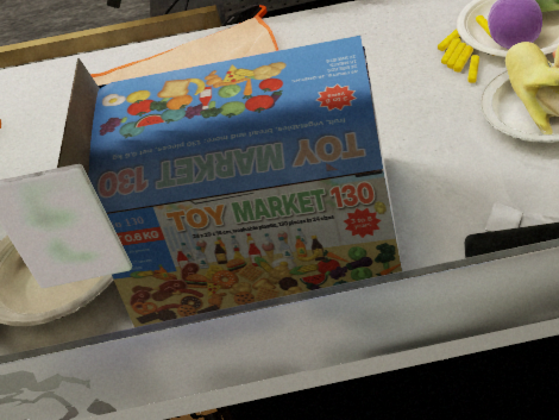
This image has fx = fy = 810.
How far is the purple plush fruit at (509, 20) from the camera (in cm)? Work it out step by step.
Physical size ≈ 7.1 cm
Endpoints: (489, 26), (541, 13)
Apparent size = sqrt((541 - 489)^2 + (26 - 13)^2) = 54 px
Distance from the camera = focal length * physical size / apparent size = 810 * 7.1 / 54 = 106.5 cm
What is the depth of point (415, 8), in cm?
121.4
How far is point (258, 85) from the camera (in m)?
0.811
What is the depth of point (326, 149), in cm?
73.8
